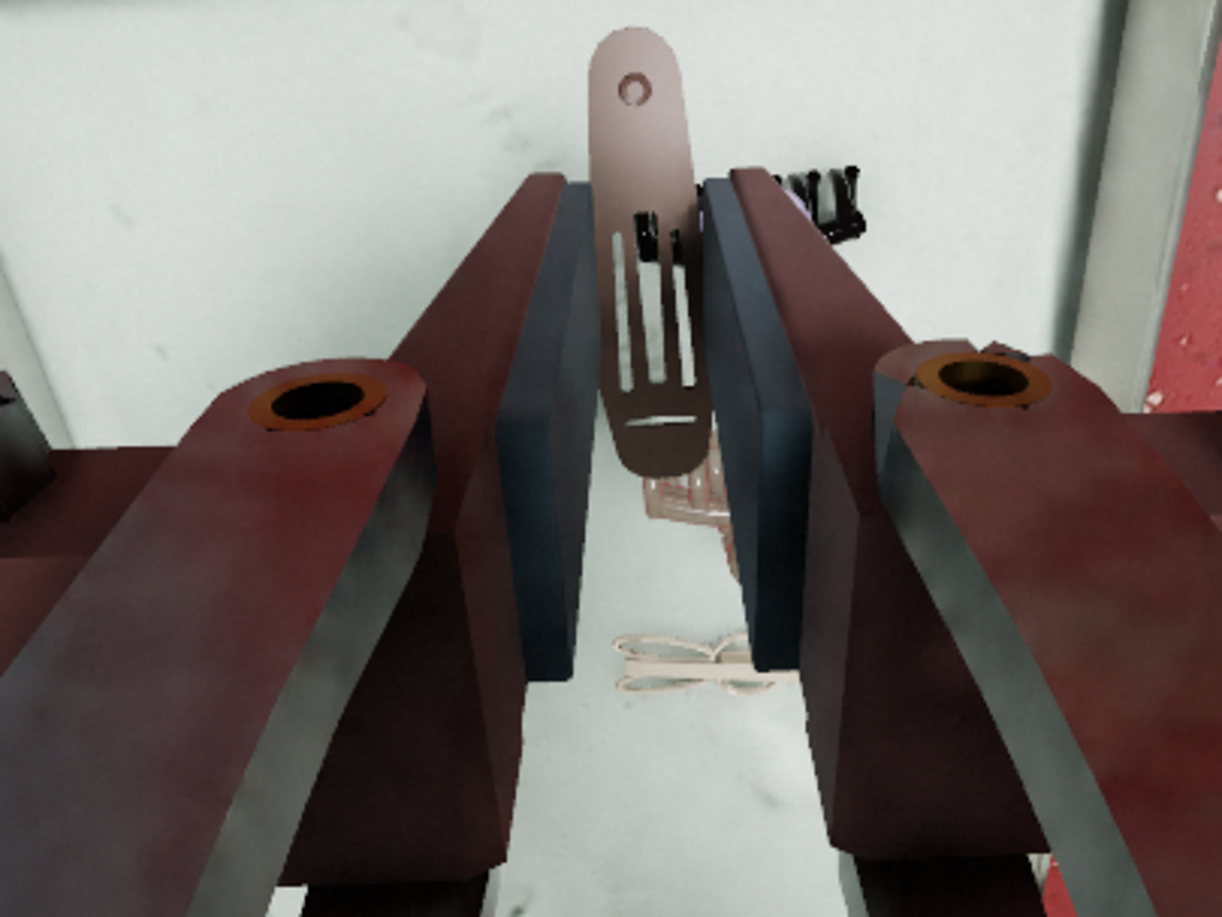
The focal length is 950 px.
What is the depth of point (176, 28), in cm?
16.3
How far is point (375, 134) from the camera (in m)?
0.172
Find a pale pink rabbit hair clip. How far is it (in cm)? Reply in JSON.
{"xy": [719, 671], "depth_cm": 22.8}
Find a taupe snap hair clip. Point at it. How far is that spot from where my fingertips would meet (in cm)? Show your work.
Where the fingertips would meet: at (650, 268), depth ≈ 10.8 cm
Taupe snap hair clip: at (650, 164), depth ≈ 10.2 cm
Ahead = object depth - fingertip depth = 10.2 - 10.8 = -0.6 cm
Right of the fingertips ≈ 0.0 cm
Down from the fingertips ≈ -1.0 cm
Total distance = sqrt(ahead^2 + right^2 + down^2) = sqrt((-0.6)^2 + 0.0^2 + (-1.0)^2) = 1.2 cm
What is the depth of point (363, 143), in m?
0.173
